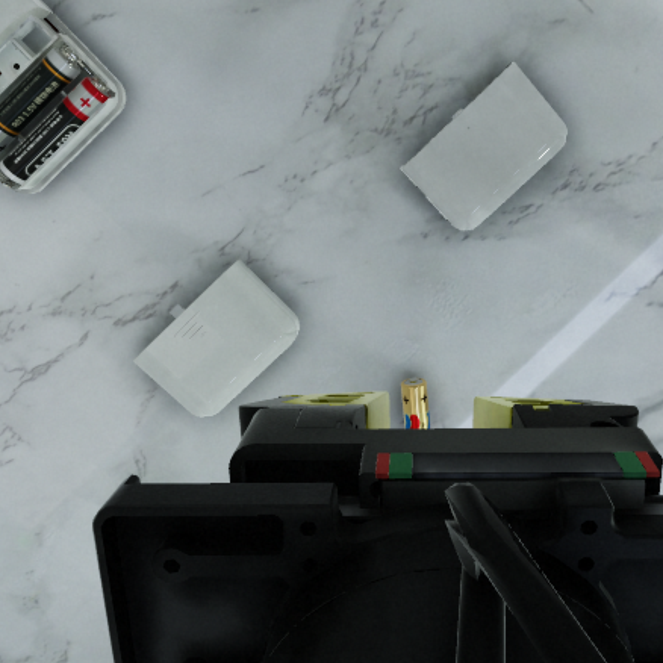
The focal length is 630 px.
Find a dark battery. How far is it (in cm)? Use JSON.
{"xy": [47, 133], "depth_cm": 21.0}
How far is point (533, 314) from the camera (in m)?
0.25
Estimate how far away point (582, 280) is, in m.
0.25
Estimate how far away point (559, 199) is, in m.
0.24
